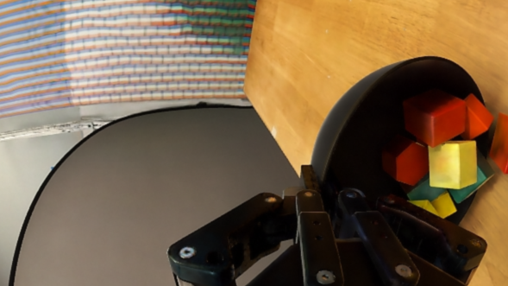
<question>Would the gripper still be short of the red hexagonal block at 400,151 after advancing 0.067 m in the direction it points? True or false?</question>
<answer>False</answer>
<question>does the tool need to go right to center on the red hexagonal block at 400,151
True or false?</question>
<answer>True</answer>
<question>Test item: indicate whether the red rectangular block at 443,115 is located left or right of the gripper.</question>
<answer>Right</answer>
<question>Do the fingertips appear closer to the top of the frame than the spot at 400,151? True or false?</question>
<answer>False</answer>
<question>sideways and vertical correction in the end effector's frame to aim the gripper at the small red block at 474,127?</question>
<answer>Right: 13 cm, up: 4 cm</answer>
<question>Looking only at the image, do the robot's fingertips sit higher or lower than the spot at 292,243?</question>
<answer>Higher</answer>
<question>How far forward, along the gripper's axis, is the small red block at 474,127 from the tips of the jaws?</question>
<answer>~1 cm</answer>
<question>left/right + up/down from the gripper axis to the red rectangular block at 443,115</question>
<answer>Right: 9 cm, up: 4 cm</answer>
